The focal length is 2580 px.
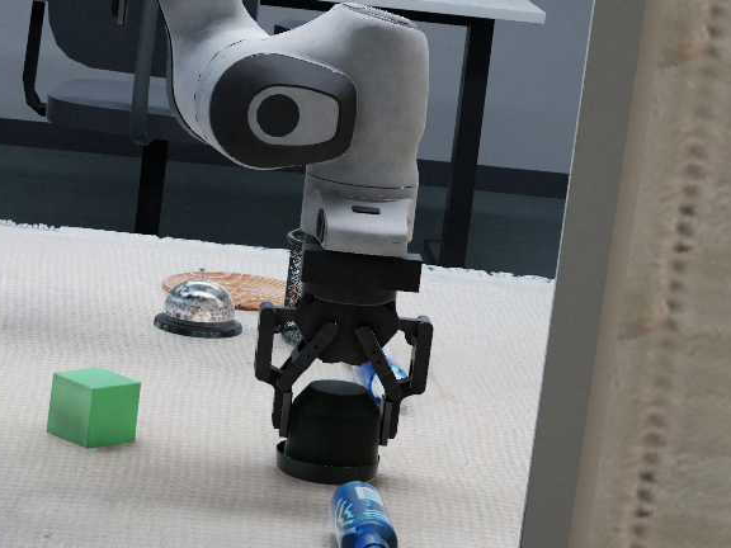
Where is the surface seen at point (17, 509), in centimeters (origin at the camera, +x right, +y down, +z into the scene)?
(-25.2, 17.0, 187.2)

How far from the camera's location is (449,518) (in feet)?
6.466

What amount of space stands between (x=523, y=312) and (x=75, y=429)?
0.794 meters

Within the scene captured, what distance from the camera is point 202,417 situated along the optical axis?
2175mm

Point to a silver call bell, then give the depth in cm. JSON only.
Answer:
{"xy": [188, 317], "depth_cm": 246.1}

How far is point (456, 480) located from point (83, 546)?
38.2 centimetres

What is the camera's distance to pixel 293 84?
192.0cm

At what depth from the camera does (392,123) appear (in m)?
1.962

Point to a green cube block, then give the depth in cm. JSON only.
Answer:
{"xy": [105, 417], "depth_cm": 205.1}

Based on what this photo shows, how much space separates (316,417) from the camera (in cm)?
201.7

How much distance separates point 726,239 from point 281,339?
1.097m

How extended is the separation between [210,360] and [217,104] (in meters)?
0.492

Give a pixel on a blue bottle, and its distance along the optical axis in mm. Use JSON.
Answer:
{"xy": [367, 521], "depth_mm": 1804}

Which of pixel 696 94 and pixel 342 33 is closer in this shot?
pixel 696 94

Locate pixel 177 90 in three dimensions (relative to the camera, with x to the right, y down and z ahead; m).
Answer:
(-0.148, -0.144, 2.029)

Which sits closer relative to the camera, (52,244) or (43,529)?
(43,529)

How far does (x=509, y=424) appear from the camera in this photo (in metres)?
2.269

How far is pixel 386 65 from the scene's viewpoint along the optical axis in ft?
6.407

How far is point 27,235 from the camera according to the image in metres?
2.839

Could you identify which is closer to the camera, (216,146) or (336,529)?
(336,529)

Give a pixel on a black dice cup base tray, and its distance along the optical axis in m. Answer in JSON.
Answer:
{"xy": [328, 472], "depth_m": 2.016}
